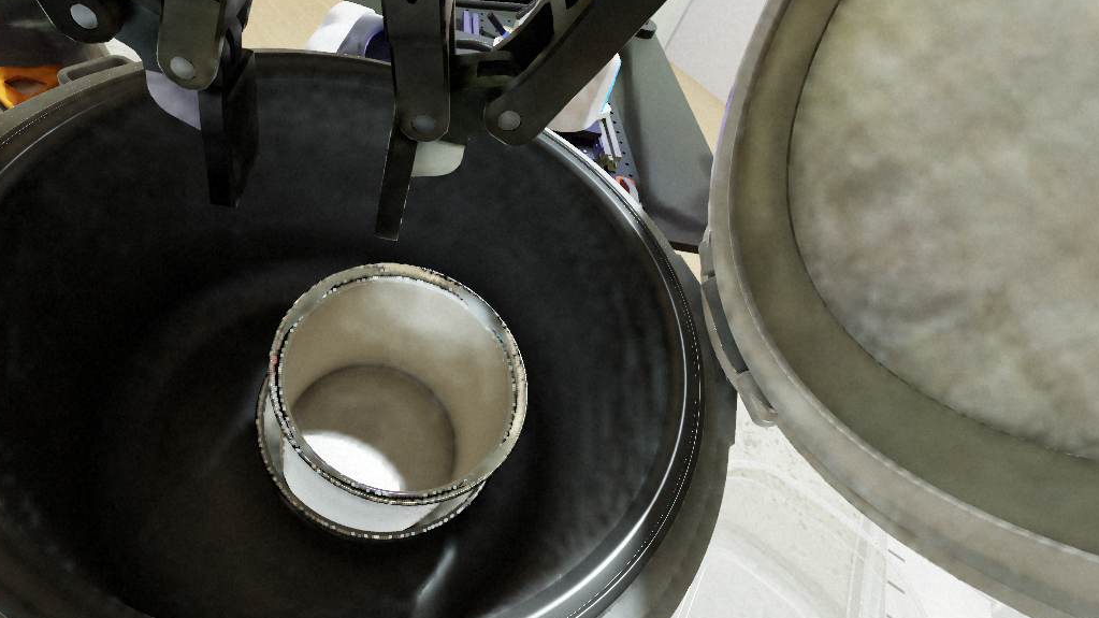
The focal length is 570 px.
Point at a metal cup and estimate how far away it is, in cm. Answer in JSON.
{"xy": [433, 381], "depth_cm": 30.9}
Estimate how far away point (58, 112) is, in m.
0.194
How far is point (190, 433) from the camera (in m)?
0.272
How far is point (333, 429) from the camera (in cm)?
28.6
